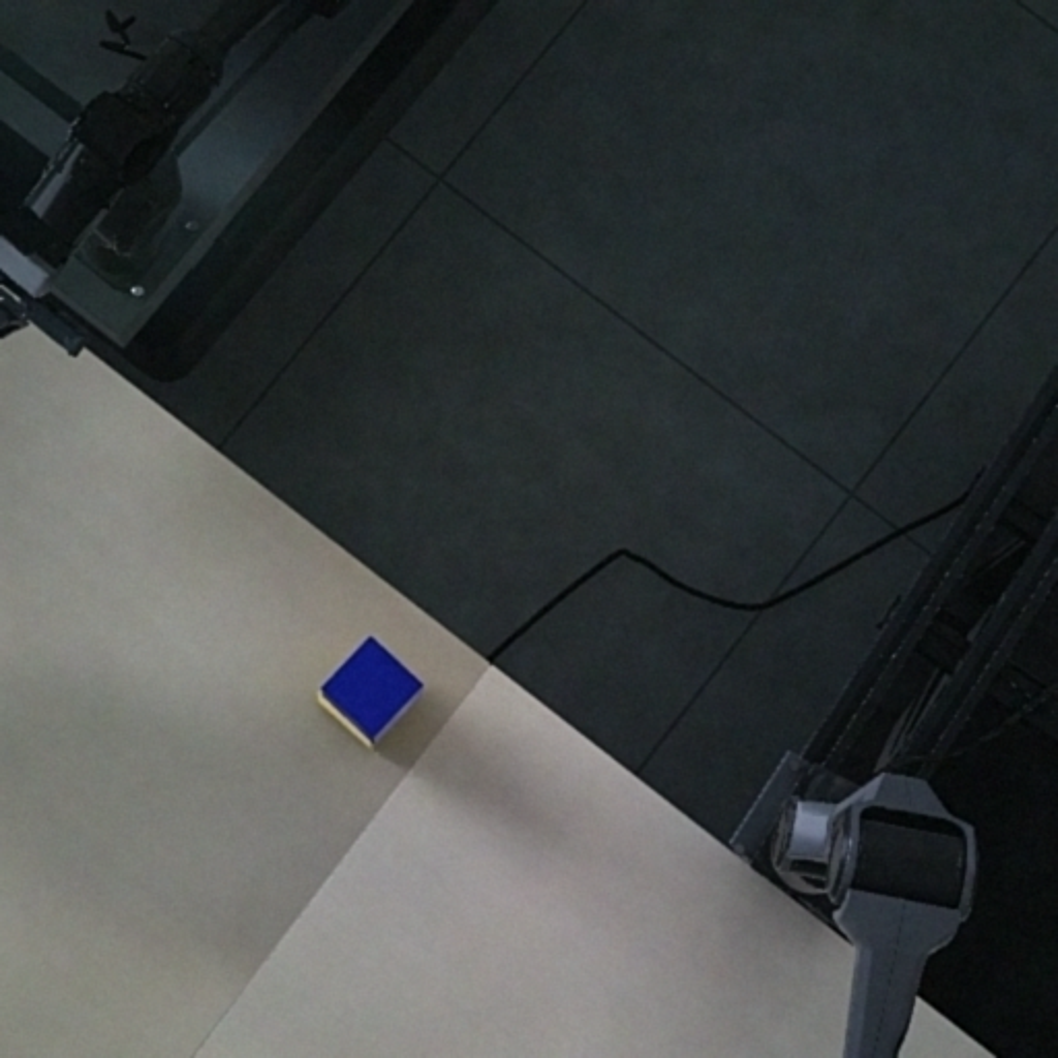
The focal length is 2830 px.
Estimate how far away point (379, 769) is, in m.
2.420
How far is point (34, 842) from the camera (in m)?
2.395
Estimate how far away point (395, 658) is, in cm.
243.7
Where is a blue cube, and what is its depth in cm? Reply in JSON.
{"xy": [387, 685], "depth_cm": 231.2}
